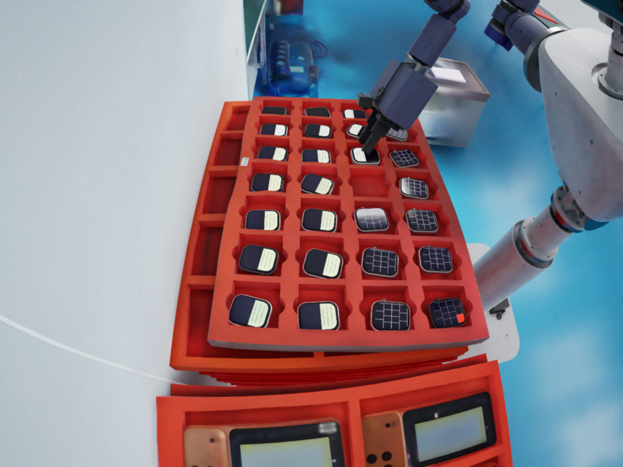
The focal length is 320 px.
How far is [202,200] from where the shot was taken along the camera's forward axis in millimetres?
514

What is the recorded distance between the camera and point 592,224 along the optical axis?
0.529 meters

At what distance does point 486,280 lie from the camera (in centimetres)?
89.0

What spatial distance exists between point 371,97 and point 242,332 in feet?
1.301

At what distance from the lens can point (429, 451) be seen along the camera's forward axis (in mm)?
274

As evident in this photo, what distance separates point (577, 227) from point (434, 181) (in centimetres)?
42.0

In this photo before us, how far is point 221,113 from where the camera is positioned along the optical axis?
0.659m

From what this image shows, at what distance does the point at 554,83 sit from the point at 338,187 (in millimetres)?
420

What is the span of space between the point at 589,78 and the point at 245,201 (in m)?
0.582

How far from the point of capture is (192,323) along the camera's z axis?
0.399 m

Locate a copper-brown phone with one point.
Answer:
(384, 444)

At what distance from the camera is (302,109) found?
0.652 m

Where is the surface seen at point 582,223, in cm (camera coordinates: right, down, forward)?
(60.2, -2.2, 53.8)

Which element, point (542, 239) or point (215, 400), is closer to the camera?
point (215, 400)

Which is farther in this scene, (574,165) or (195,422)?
(574,165)

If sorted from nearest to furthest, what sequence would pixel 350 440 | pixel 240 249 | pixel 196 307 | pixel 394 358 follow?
pixel 350 440
pixel 394 358
pixel 196 307
pixel 240 249

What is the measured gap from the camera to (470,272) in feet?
1.359

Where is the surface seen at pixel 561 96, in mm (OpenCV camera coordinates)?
(407, -224, 380)
